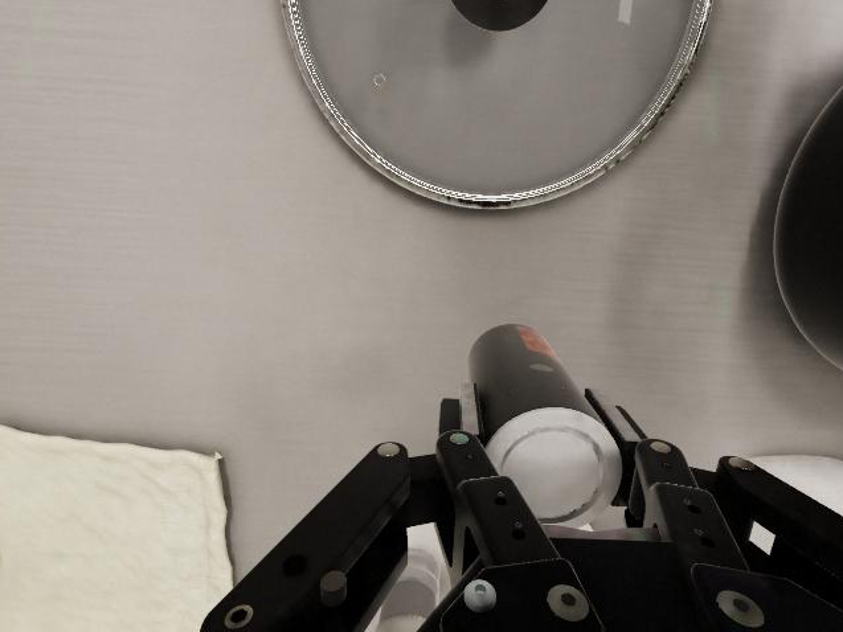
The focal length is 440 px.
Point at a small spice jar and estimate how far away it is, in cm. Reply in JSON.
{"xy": [512, 351], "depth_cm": 16.7}
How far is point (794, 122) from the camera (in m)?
0.271
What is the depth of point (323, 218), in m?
0.290
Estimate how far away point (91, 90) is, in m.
0.269
